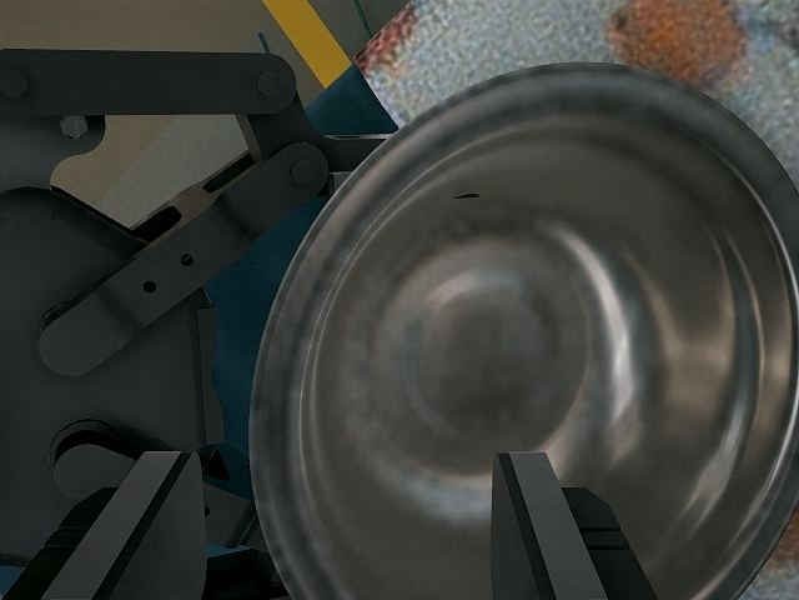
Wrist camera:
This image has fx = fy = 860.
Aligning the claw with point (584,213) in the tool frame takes 2 in right and 1 in up.
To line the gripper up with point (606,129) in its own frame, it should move 2 in right and 2 in up.
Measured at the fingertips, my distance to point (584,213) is 5 in.
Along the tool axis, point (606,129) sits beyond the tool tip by 3 in.
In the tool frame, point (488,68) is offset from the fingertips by 1 in right, 2 in up and 5 in forward.
